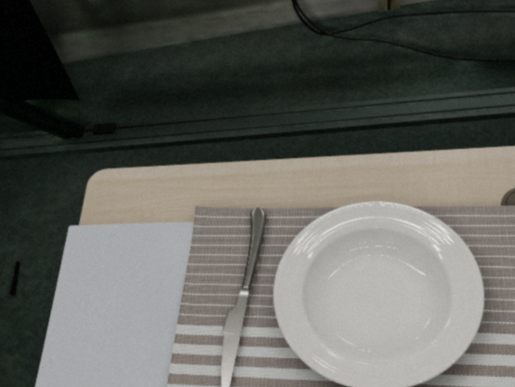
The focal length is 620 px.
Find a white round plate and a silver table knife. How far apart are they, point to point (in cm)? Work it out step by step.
White round plate: pixel (340, 285), depth ≈ 66.4 cm
Silver table knife: pixel (259, 218), depth ≈ 72.2 cm
Gap in the image plane ≈ 11.6 cm
Depth gap = 72.2 - 66.4 = 5.8 cm
Distance = √(gap in the image plane² + depth gap²) = √(11.6² + 5.8²) = 13.0 cm
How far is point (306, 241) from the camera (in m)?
0.667
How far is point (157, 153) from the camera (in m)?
1.643
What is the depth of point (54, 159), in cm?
169.1
